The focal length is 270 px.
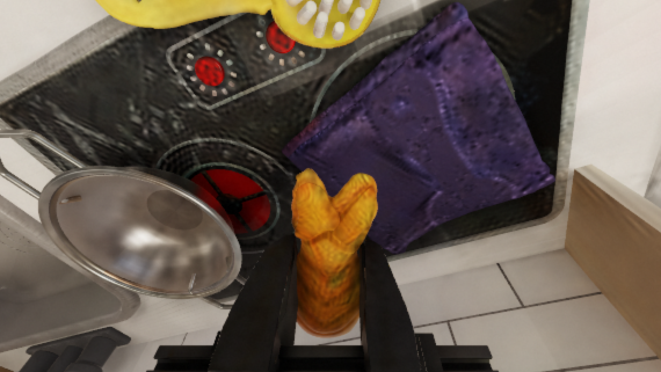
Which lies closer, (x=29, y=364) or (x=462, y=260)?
(x=462, y=260)

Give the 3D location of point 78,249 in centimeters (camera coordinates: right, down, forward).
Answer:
(-14.1, 3.6, 15.6)

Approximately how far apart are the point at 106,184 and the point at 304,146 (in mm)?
112

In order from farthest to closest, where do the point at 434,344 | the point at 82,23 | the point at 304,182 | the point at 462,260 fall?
the point at 462,260, the point at 82,23, the point at 304,182, the point at 434,344

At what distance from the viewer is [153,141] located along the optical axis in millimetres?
147

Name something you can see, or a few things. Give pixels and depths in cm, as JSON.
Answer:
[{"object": "purple folded cloth", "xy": [422, 118], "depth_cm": 12.5}, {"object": "orange toy", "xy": [320, 256], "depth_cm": 9.5}, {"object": "silver pan", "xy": [183, 240], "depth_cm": 18.6}]

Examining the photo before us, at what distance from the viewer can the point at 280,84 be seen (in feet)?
0.419

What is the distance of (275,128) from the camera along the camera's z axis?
140 mm

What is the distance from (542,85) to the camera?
0.407 feet

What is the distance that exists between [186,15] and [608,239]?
233mm

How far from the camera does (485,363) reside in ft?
0.255

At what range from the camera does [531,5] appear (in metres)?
0.107

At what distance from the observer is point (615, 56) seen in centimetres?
12.0

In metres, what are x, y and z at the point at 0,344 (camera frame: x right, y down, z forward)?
(-0.334, 0.161, 0.284)

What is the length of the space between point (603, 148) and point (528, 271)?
3.70 inches

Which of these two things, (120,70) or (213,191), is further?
(213,191)

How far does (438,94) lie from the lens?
0.390 feet

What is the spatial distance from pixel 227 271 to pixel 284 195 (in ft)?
0.187
